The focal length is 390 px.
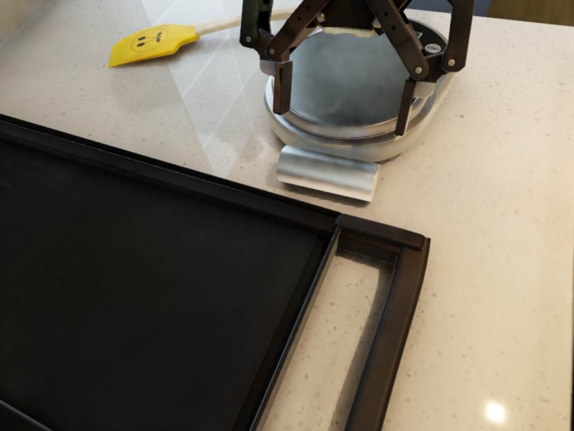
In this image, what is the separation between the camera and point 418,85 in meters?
0.253

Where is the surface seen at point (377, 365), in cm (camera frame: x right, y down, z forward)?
(5.3, 8.8, 23.0)

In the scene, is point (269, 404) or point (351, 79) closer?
point (269, 404)

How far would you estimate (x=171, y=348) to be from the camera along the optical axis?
257mm

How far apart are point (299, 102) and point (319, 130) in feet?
0.115

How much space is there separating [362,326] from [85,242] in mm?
223

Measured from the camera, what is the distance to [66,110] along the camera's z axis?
431 millimetres

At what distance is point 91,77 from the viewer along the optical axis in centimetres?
45.8

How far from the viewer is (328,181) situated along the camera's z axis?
31.0cm

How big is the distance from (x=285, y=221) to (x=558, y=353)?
0.198m

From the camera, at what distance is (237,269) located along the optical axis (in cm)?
28.4

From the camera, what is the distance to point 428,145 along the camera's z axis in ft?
1.144

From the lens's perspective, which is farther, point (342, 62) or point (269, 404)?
point (342, 62)

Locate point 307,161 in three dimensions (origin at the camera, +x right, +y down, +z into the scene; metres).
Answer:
(0.017, -0.043, 0.314)

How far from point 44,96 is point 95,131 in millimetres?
100

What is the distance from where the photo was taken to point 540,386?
9.34 inches

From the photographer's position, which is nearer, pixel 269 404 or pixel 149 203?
pixel 269 404
